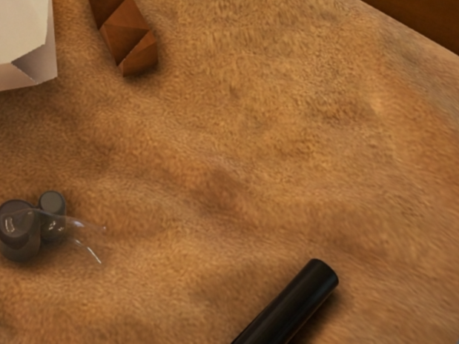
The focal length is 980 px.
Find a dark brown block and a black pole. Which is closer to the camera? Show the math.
Dark brown block: pixel (133, 47), depth ≈ 52.3 cm
Black pole: pixel (305, 302), depth ≈ 42.4 cm
Compare the depths: 42.4 < 52.3
Answer: black pole
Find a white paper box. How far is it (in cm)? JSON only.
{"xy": [0, 6], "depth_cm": 45.7}
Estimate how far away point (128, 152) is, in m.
0.50
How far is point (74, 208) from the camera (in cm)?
47.4
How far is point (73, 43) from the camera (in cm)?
53.6
